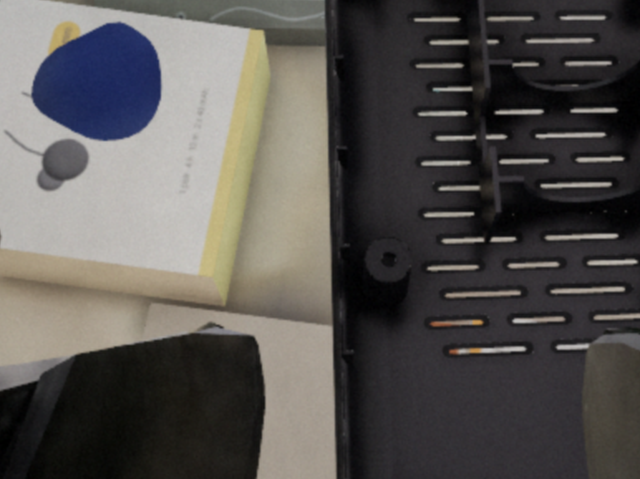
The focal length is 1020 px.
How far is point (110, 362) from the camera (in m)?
0.062
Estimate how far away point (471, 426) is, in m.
0.202
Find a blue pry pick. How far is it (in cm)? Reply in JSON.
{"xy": [103, 90], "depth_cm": 22.1}
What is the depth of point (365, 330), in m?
0.206
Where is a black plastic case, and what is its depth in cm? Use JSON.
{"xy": [521, 473], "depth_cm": 20.0}
